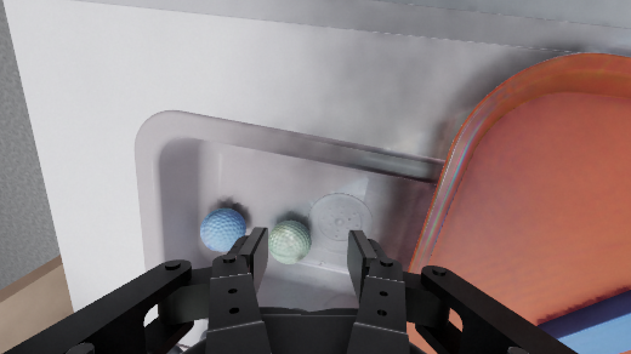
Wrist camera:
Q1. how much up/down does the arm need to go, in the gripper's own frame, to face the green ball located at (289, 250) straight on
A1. down by 3.9 cm

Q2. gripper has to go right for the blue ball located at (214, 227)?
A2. no

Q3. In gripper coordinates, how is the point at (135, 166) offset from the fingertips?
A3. left by 12.7 cm / up by 3.6 cm / forward by 6.9 cm

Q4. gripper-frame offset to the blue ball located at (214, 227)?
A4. left by 8.3 cm / down by 2.1 cm / forward by 9.8 cm

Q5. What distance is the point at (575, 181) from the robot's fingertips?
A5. 15.9 cm

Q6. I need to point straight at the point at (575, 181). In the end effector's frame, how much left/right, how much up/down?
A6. right by 15.5 cm / up by 3.3 cm

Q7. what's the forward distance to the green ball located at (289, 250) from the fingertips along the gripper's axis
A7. 8.7 cm

